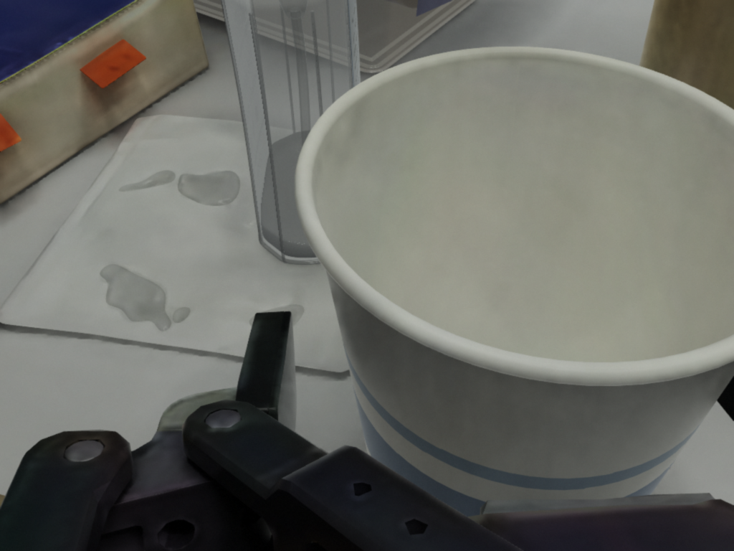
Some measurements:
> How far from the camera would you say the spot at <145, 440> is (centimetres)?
The camera is 23.7 centimetres from the spot at <145, 440>.
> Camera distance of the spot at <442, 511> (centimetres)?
Roughly 8.7 centimetres from the viewpoint.
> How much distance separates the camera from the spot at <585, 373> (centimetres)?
That's 10.6 centimetres.
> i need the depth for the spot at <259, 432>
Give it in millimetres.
Roughly 110 millimetres.
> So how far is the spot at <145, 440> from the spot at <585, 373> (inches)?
Close to 6.5 inches.
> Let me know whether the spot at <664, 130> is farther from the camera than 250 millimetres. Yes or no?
No
